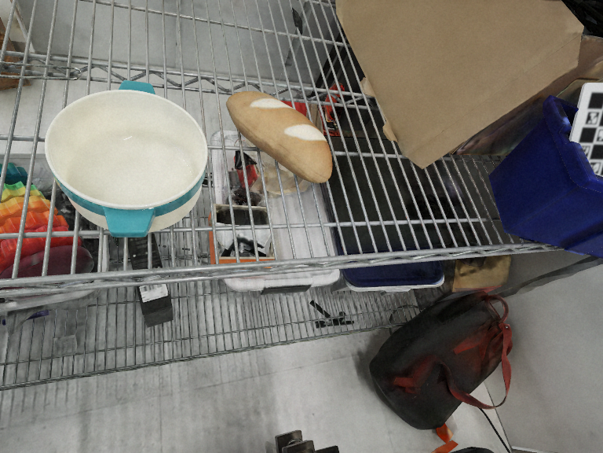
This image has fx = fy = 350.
For the rucksack at <449, 364> and the blue plastic bin at <539, 178>, which is farther from the camera?
Answer: The rucksack, it's more distant.
At what distance from the camera does the spot at pixel <507, 177> appear? A rough figure will do.
Answer: The depth is 47 cm.
Along the viewing direction, how far away is the brown bread loaf at <310, 152>? A rough figure will do.
Answer: 37 cm.
What's the z-distance of the long black box at <159, 298> from the camera? A rough figure will do.
Answer: Roughly 75 cm.
Estimate how far from the lens the spot at pixel <83, 139> is. A rough figure will do.
Answer: Looks like 33 cm.
Which of the spot at pixel <180, 101> and the spot at pixel <470, 341> is the camera farther from?
Answer: It would be the spot at pixel <180, 101>.
